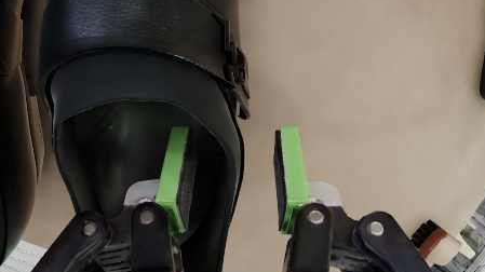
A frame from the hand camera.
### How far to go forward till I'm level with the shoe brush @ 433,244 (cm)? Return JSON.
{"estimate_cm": 4.3}

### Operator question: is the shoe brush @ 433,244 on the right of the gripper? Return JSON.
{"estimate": true}

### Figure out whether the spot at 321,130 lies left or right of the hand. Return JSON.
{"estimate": "right"}

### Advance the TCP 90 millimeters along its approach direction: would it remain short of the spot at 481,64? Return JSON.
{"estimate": true}

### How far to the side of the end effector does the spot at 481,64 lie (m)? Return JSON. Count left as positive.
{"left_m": -0.270}

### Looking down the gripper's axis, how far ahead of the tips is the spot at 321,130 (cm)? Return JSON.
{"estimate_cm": 7.3}

